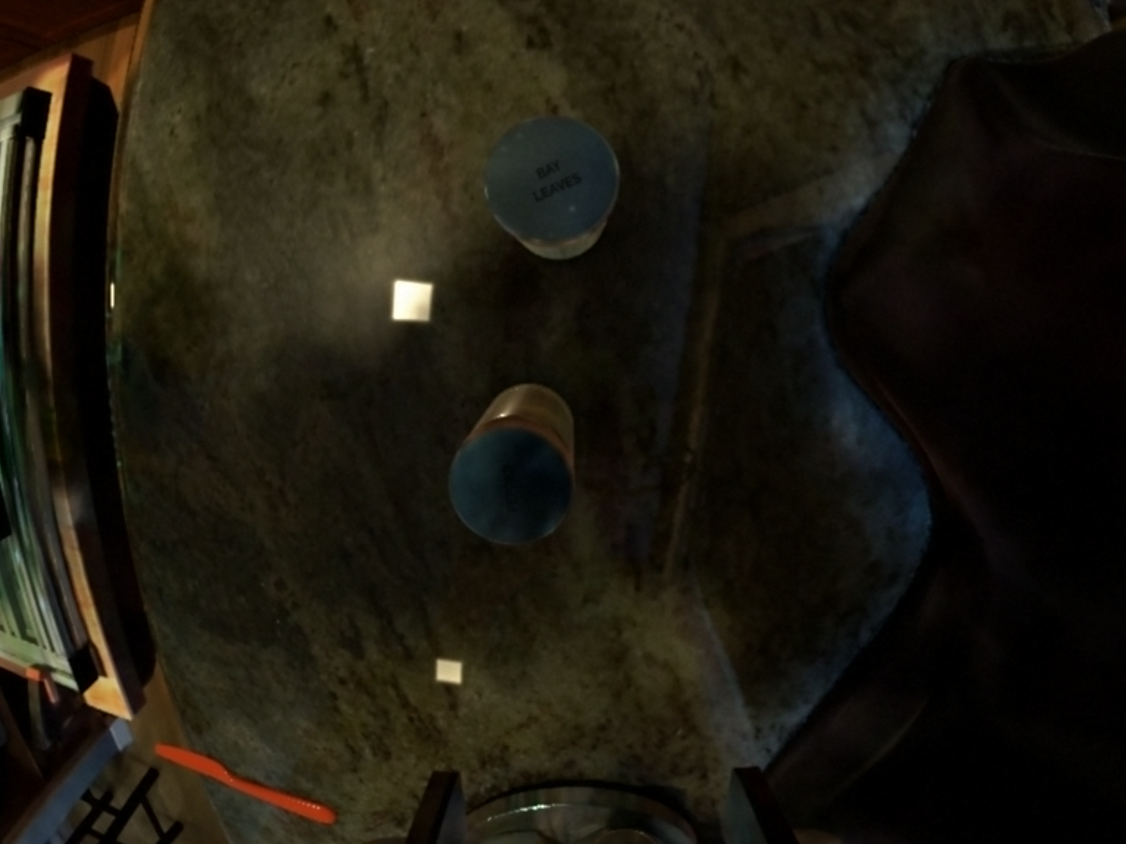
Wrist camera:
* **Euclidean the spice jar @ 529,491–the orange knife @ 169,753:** 0.436 meters
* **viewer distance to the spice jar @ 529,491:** 0.202 meters
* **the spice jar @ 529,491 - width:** 0.042 meters
